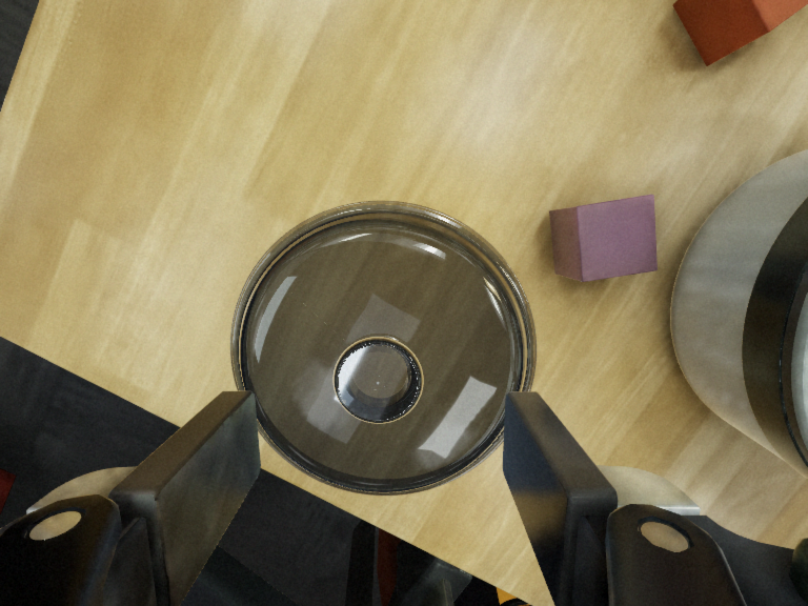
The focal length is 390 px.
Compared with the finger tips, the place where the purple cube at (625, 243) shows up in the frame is higher.
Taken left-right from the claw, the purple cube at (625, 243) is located 79 mm to the right.
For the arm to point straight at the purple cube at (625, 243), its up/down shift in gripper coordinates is 44 mm up.
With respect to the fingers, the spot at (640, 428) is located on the right.
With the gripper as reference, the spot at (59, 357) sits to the left.
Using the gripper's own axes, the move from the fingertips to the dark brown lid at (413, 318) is 9 mm to the right, 17 mm up and 48 mm forward.
